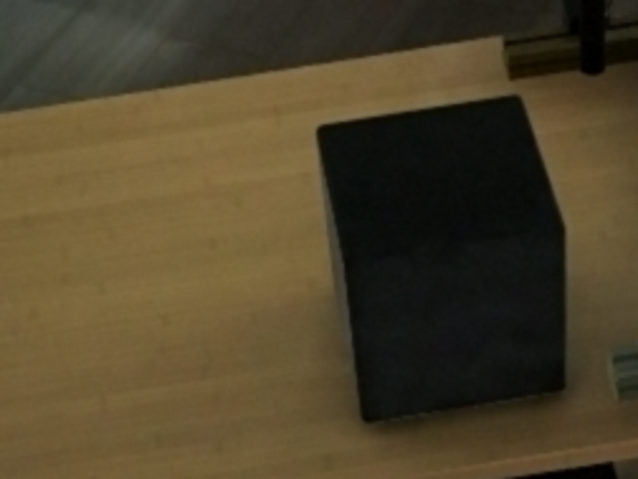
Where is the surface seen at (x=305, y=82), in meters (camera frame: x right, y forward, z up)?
(-0.015, 2.185, 0.170)

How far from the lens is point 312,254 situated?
78.26 inches

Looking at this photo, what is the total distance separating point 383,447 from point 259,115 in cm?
49.0

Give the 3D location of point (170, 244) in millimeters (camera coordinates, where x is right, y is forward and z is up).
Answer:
(-148, 2017, -5)

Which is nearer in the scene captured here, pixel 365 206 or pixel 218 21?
pixel 365 206

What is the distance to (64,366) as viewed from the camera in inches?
75.08

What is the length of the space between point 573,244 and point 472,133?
24.0 centimetres

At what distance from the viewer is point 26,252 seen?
2.027 metres

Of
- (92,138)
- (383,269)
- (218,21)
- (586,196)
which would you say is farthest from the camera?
(218,21)

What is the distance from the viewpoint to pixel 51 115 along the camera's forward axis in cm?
218.2

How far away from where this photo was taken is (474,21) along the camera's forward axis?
3.406 metres

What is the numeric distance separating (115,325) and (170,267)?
9.1 centimetres

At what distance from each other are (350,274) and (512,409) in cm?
23.4

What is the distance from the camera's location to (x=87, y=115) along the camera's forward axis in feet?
7.143

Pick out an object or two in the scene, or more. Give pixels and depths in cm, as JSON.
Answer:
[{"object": "black box", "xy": [406, 188], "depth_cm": 173.3}]

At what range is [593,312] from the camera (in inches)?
74.65

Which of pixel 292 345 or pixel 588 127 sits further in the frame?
pixel 588 127

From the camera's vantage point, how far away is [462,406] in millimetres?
1816
